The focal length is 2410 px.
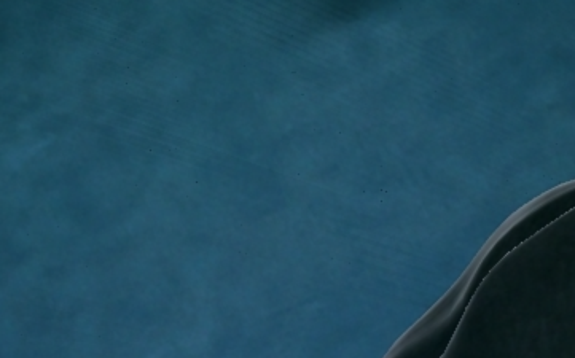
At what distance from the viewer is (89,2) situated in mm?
711

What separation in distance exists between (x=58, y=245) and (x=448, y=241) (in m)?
0.11

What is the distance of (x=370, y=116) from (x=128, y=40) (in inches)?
2.98

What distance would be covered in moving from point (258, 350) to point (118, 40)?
0.360 feet

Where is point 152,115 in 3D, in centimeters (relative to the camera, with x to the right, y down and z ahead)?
(-3.9, -1.8, 69.1)

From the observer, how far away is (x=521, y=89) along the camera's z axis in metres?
0.69

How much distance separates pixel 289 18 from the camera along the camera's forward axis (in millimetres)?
706

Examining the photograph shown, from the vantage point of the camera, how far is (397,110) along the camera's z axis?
68.9 centimetres

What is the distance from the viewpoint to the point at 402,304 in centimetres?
65.8

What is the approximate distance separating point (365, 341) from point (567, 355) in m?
0.17

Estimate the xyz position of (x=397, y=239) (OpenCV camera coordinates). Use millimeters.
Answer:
(30, 17, 668)

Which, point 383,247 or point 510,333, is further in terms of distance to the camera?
point 383,247

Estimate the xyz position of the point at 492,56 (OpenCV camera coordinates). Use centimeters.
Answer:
(5.9, -3.5, 69.7)

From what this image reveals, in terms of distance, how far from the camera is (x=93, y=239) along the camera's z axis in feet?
2.20

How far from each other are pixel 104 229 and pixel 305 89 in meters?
0.07

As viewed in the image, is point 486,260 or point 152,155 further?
point 152,155

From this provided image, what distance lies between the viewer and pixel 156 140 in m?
0.69

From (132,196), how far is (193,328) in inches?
1.79

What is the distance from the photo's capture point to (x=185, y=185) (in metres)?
0.68

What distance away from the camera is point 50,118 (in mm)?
692
